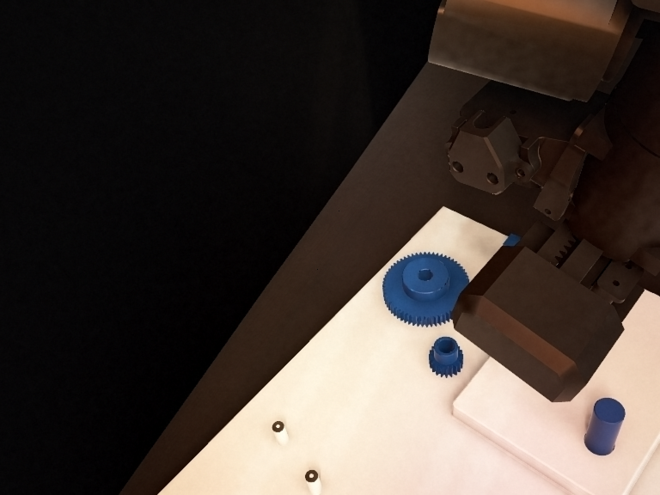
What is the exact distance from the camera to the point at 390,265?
53.0cm

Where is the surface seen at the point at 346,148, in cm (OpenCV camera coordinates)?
(3.6, -21.6, 151.4)

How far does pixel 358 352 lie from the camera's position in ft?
1.58

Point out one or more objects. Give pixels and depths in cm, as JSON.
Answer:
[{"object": "small blue cylinder", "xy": [605, 428], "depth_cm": 37.5}, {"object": "small blue gear", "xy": [442, 360], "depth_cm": 45.0}]

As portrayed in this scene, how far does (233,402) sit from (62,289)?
46.1 centimetres

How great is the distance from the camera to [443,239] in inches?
21.31

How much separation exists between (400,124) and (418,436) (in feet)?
1.06

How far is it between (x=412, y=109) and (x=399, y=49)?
91.9cm

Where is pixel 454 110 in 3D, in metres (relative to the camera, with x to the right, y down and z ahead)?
(0.118, -0.130, 0.658)

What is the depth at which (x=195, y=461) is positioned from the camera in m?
0.44

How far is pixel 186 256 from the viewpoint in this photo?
106.7 centimetres

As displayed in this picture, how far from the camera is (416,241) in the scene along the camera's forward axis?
543mm

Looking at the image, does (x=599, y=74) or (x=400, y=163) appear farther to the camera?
(x=400, y=163)

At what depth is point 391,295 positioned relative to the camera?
0.50 meters

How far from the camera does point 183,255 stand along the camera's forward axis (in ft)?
3.47

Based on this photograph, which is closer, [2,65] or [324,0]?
[2,65]

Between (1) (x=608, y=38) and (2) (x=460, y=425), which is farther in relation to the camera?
(2) (x=460, y=425)

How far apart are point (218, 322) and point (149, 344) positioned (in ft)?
0.61
